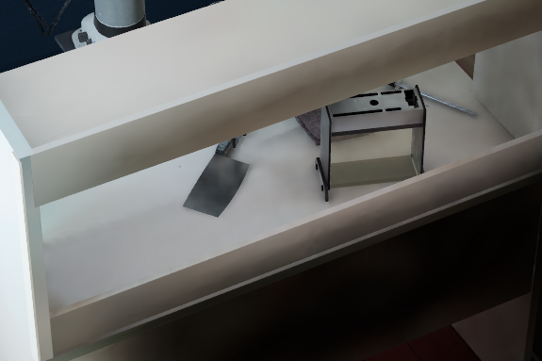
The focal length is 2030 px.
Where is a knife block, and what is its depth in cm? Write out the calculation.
Pixel: (360, 139)
Edges: (320, 154), (426, 125)
Span in the image = √((426 − 320)² + (154 − 125)²) = 110 px
True span ≈ 23.4 cm
Depth = focal length × true span ÷ span in the image = 2030 × 23.4 ÷ 110 = 431.8 cm
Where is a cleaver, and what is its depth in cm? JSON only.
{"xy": [222, 188], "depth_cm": 428.6}
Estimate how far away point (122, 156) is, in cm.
368.9
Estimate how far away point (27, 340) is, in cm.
394.2
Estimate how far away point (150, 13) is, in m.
5.48
